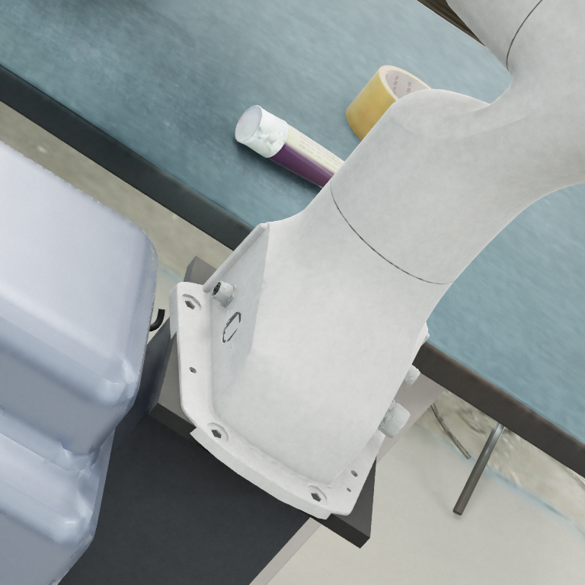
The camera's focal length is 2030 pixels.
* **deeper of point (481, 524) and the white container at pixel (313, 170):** Point (481, 524)
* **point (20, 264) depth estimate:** 129 centimeters
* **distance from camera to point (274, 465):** 133 centimeters
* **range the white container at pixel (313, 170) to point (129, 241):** 34 centimeters
